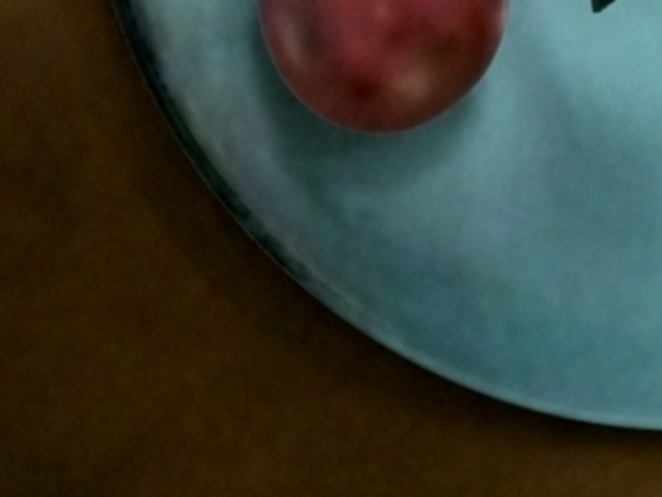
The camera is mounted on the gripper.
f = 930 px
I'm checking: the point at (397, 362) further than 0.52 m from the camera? no
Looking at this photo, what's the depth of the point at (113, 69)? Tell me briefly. Roughly 0.207 m from the viewpoint.
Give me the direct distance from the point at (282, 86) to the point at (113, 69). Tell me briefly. Around 0.038 m, point to point.
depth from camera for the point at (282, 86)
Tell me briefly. Maybe 0.205 m.
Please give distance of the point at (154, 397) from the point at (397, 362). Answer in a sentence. That's roughly 0.056 m.
